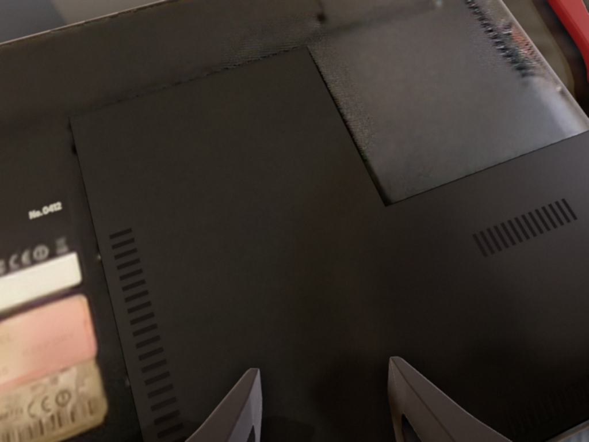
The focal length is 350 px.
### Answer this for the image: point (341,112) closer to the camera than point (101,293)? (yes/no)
No.

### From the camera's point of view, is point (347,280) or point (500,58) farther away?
Point (500,58).

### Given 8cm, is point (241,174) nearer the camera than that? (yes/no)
No.

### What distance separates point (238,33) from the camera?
16.7cm.

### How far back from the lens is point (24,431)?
11.5cm.

